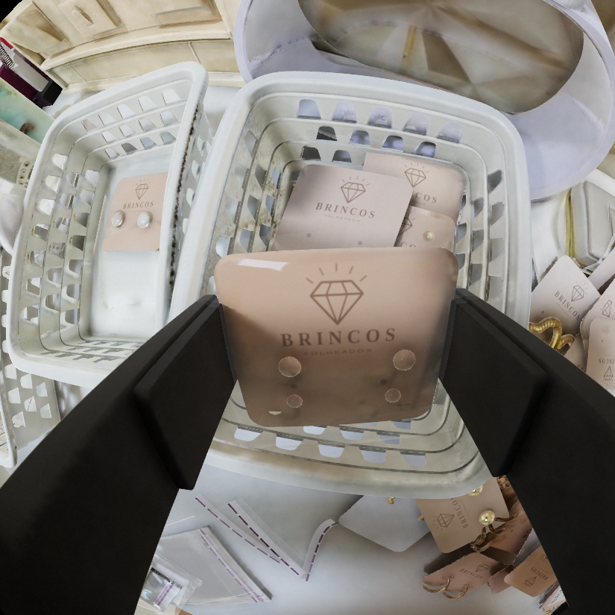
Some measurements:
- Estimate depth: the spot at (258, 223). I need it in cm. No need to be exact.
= 13
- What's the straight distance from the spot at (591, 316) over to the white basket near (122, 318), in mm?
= 274
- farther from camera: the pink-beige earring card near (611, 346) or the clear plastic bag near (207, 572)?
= clear plastic bag
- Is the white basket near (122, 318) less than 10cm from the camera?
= no
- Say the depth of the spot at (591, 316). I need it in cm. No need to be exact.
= 11
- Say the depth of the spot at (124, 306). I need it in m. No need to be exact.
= 0.16
